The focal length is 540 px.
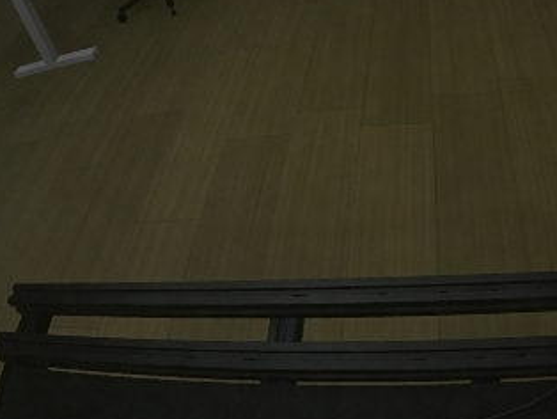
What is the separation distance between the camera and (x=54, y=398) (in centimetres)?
57.3

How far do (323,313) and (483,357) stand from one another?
17.1 centimetres

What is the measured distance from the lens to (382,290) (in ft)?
1.74

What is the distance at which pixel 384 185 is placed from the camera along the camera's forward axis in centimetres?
166.2

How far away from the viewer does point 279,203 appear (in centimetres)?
172.6

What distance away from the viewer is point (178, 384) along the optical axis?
54.4cm

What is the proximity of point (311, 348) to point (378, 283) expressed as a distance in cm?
9.5

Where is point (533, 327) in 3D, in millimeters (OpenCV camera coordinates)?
(627, 293, 1223)

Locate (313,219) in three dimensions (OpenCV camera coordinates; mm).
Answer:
(105, 30, 1646)

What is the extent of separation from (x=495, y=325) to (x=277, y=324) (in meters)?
0.89

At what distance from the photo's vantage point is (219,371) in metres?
0.54

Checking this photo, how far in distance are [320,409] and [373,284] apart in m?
0.13

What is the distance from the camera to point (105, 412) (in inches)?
21.43

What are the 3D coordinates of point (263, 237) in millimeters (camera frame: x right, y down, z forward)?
(-46, 83, 1652)

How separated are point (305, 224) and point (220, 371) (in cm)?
113.0

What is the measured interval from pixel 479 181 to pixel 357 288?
1.17 metres

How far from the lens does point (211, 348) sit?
53.4 cm

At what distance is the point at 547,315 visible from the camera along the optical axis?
4.043 feet
